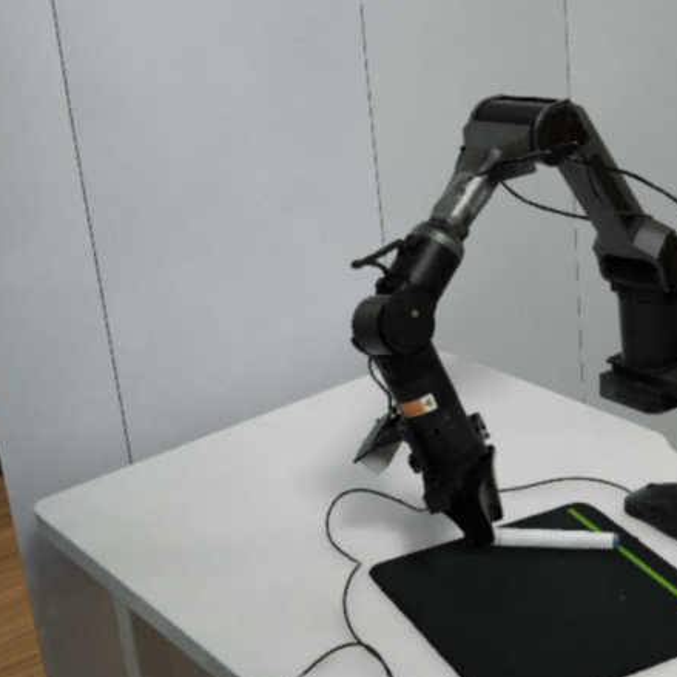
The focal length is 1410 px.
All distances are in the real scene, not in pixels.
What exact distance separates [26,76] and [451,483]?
630mm

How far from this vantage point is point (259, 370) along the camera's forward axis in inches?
69.78

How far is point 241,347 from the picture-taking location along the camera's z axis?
1.75 m

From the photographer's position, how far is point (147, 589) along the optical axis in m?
1.38

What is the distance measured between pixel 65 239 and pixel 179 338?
197 millimetres

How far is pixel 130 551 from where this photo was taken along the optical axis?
57.45 inches

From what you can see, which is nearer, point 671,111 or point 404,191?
point 404,191

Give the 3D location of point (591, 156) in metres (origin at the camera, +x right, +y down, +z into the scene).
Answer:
(0.265, -0.191, 1.460)

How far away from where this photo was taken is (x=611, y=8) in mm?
2072

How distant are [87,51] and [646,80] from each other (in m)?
0.99

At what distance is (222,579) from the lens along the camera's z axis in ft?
4.55

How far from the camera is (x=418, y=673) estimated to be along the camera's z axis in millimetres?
1205

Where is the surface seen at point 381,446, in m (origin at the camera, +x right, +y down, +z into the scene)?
(0.042, 0.103, 1.351)

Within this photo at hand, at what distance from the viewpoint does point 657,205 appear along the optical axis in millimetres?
2253

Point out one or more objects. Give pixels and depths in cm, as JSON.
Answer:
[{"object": "white pen", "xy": [546, 542], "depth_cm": 135.8}]

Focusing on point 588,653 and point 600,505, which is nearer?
point 588,653

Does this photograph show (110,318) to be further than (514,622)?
Yes

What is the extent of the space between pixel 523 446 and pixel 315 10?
580mm
